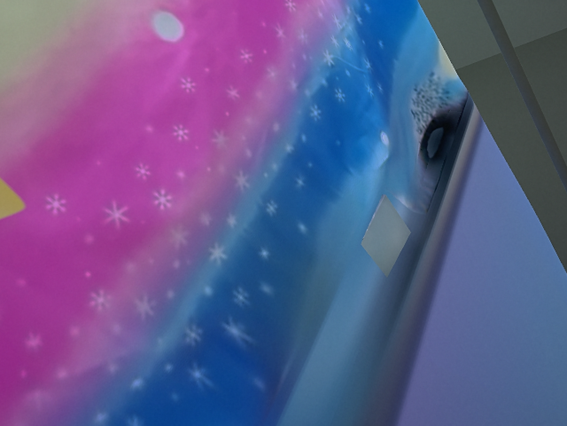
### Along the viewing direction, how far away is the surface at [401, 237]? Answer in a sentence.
The surface at [401, 237] sits about 63cm away.

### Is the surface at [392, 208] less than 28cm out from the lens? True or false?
False.

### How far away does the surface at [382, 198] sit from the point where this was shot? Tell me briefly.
61cm or so.

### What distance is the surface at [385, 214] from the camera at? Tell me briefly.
61cm.

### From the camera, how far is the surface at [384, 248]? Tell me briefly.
Depth: 60cm.

